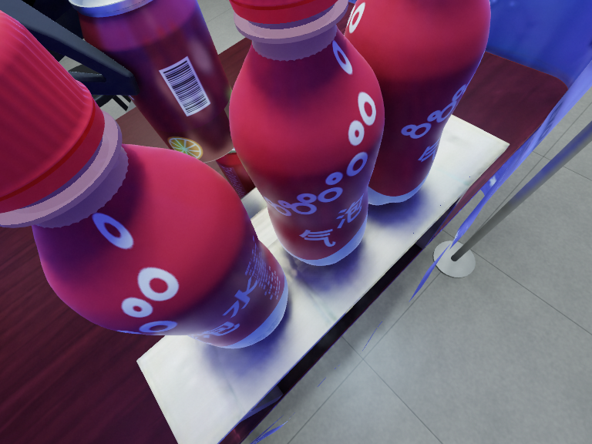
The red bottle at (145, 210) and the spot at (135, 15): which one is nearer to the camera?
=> red bottle at (145, 210)
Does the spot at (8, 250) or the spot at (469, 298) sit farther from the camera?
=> spot at (469, 298)
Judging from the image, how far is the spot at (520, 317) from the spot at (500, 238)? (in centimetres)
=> 29.9
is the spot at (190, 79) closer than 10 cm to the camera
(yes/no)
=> no
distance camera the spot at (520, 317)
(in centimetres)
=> 94.7
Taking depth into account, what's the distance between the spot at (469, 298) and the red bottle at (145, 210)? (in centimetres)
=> 118.4
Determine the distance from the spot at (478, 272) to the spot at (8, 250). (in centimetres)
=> 130.6
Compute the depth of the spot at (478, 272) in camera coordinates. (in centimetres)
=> 103.5
